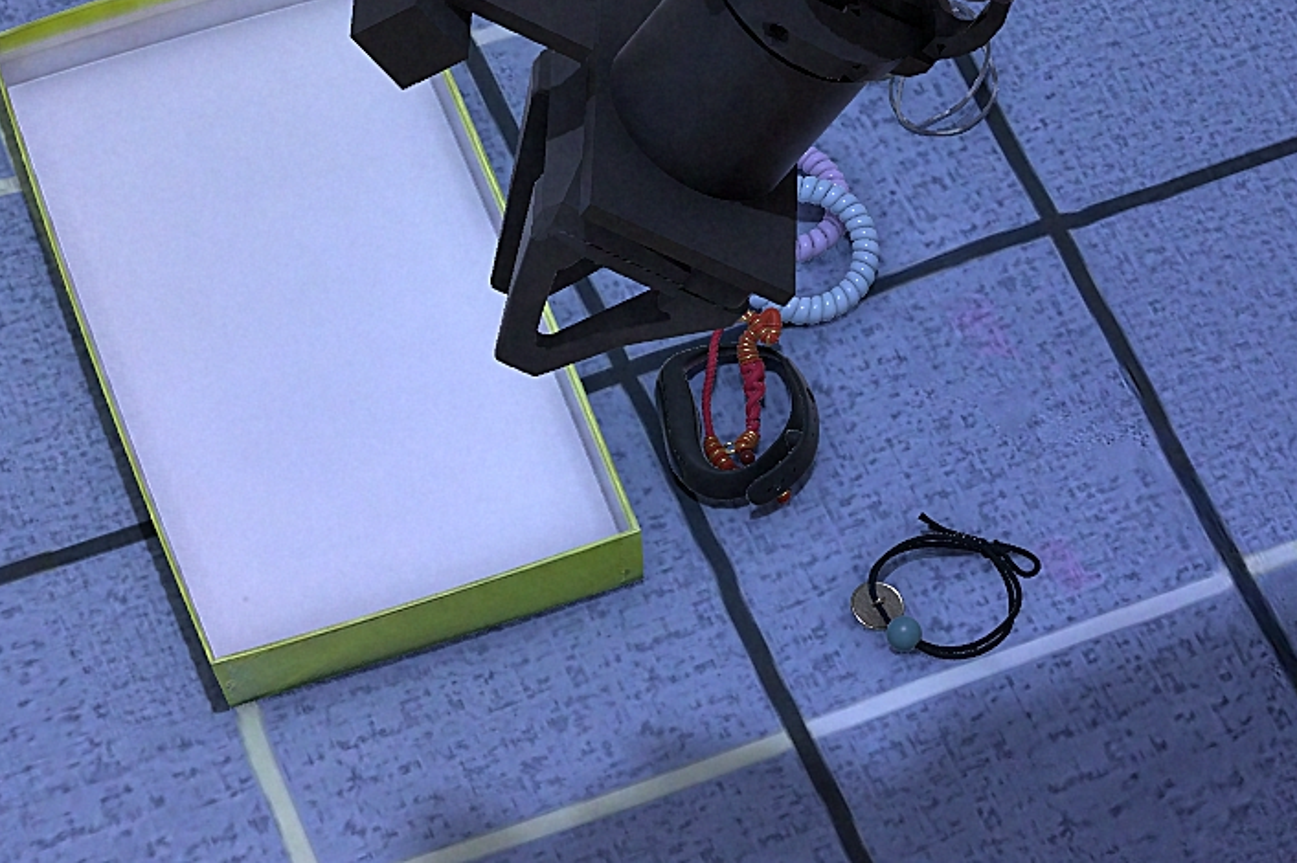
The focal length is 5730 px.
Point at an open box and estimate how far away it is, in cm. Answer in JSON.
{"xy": [173, 166], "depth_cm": 209.5}
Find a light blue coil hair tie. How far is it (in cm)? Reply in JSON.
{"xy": [827, 197], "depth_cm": 206.4}
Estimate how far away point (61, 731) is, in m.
1.96
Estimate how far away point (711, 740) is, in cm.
195.9
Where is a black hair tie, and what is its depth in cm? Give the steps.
Pixel: (888, 610)
Edges: (878, 559), (1012, 624)
Apparent span = sqrt((1012 - 878)^2 + (624 - 559)^2) = 149 px
True span: about 5.2 cm
Depth = focal length * true span / apparent span = 5730 * 5.2 / 149 = 200.0 cm
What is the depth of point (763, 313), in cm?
203.0
